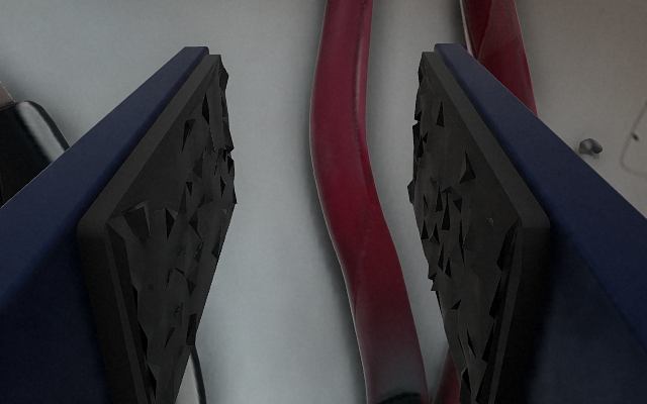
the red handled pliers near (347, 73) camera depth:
5.5 in
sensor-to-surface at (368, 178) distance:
5.4 in
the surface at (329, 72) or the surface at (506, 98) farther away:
The surface at (329, 72)
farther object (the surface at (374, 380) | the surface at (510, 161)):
The surface at (374, 380)
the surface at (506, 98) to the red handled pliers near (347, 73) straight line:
3.2 in
